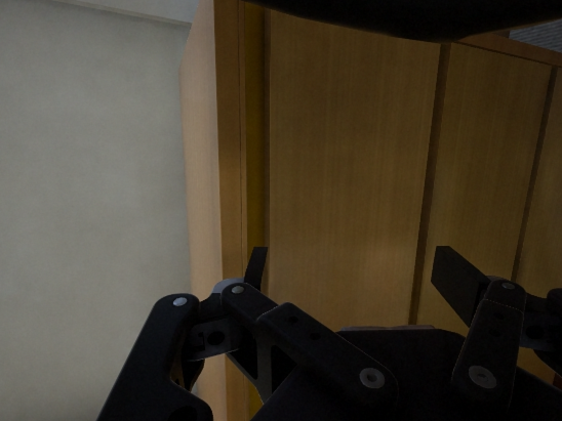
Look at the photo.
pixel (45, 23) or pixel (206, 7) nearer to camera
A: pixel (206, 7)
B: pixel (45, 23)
A
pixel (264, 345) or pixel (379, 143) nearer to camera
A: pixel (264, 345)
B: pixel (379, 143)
A
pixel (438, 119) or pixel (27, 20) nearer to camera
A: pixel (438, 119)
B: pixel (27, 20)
A
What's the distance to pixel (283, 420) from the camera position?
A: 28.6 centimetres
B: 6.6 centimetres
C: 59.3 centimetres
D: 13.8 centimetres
B
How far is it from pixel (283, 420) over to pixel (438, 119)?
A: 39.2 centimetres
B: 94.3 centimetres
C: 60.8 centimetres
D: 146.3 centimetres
A
